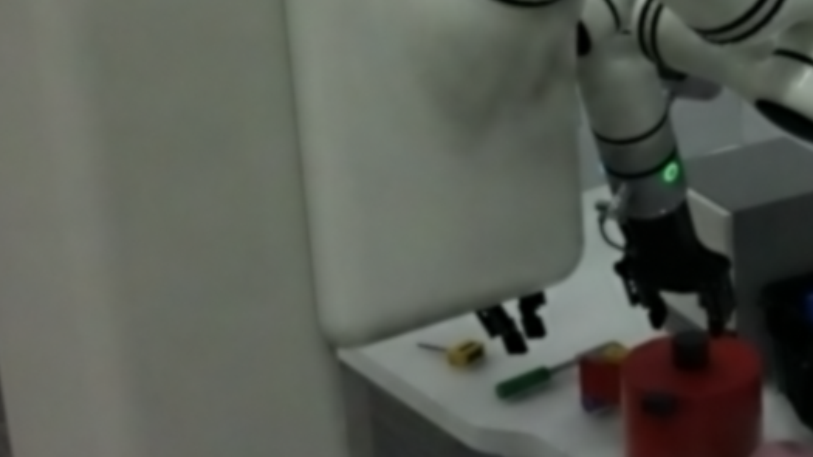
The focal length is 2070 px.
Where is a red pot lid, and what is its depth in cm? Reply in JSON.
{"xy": [703, 377], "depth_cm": 165.3}
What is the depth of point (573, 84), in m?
1.292
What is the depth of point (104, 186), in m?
1.146
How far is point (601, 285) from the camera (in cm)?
203.2
